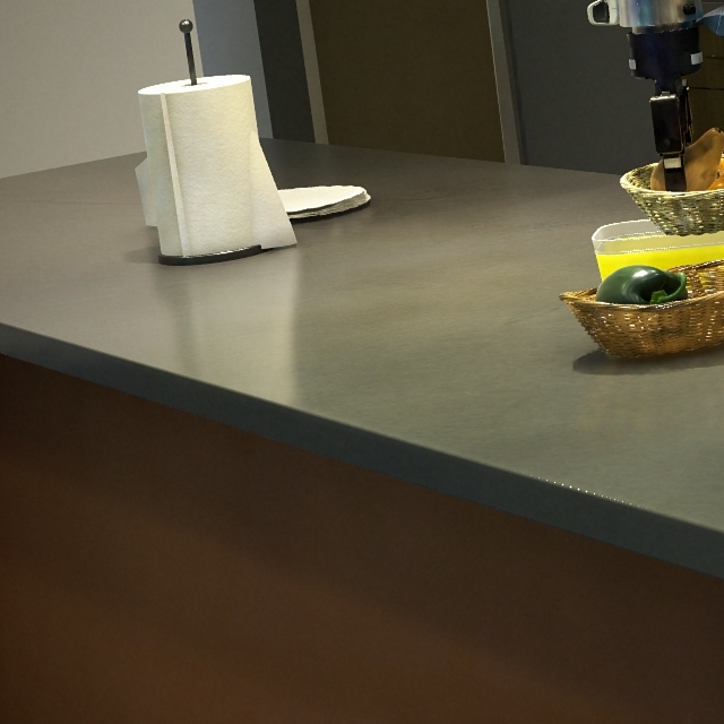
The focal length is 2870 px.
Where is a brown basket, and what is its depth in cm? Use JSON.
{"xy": [701, 328], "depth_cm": 271.4}
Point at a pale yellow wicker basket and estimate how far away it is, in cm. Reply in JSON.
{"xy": [681, 223], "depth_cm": 294.9}
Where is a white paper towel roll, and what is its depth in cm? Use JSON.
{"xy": [208, 145], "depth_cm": 359.7}
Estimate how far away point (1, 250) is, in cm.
395.2
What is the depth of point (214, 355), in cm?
301.3
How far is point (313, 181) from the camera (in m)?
4.263
